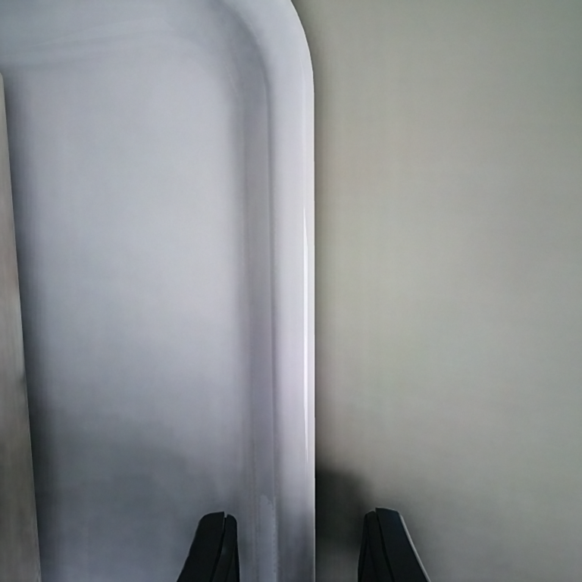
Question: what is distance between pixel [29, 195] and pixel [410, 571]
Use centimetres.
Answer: 11.4 centimetres

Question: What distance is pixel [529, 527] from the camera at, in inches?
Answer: 4.0 inches

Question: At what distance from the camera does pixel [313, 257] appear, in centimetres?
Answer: 9.1 centimetres

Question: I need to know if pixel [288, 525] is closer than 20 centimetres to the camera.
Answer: yes

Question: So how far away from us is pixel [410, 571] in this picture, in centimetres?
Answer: 8.5 centimetres

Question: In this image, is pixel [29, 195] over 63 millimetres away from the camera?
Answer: yes

